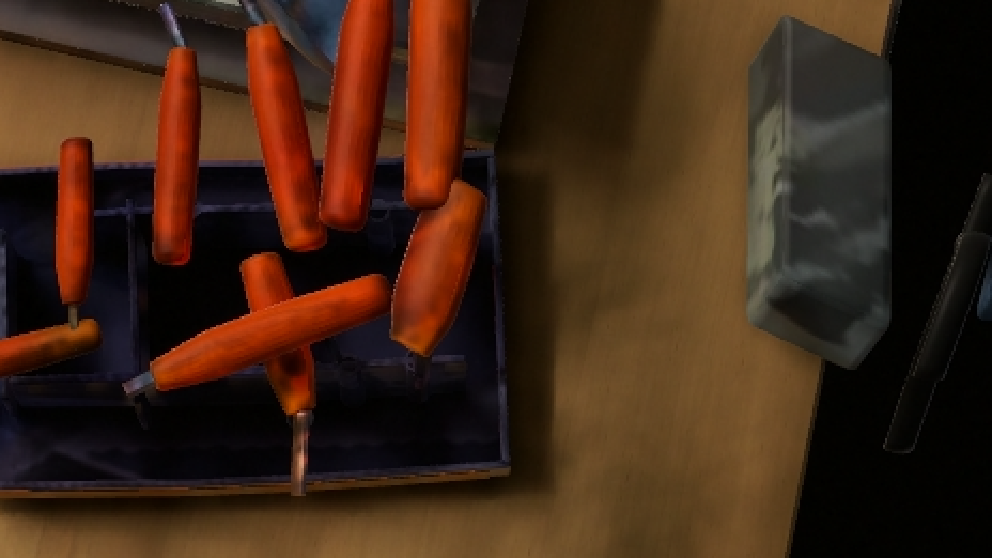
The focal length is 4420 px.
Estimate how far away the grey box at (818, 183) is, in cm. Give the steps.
Actual span ≈ 13.1 cm
Opposite edges: (818, 28), (818, 354)
Span in pixels = 354 − 28 = 326 px
Distance from the camera = focal length × actual span ÷ span in pixels = 4420 × 13.1 ÷ 326 = 177.6 cm
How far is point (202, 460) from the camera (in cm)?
177.0
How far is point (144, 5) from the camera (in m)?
1.744
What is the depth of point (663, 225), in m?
1.792
